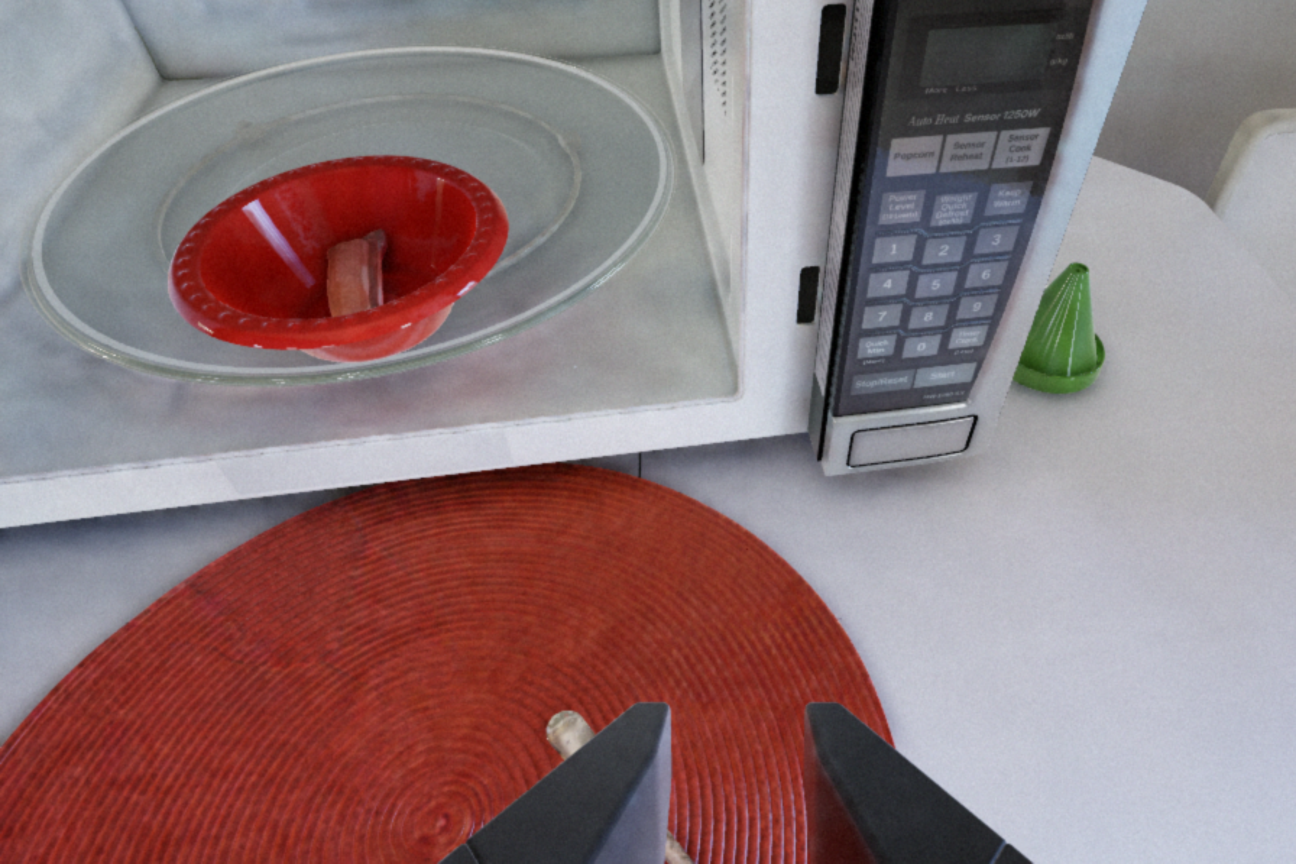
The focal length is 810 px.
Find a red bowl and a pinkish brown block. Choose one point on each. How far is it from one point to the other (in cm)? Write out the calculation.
Red bowl: at (441, 225), depth ≈ 42.3 cm
Pinkish brown block: at (347, 269), depth ≈ 40.6 cm
Difference across the image ≈ 4.9 cm
Depth difference = 42.3 - 40.6 = 1.7 cm
Straight-line distance = √(difference across the image² + depth difference²) = √(4.9² + 1.7²) = 5.2 cm
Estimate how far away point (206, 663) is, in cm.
35.9
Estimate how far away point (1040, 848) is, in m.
0.315
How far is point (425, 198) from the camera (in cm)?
42.3
